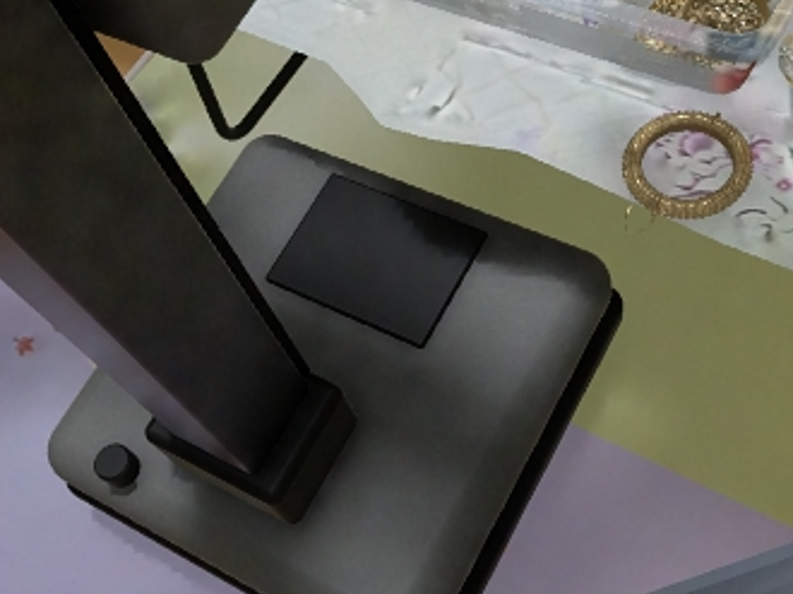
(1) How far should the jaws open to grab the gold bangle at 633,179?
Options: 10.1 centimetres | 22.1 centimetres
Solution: 10.1 centimetres
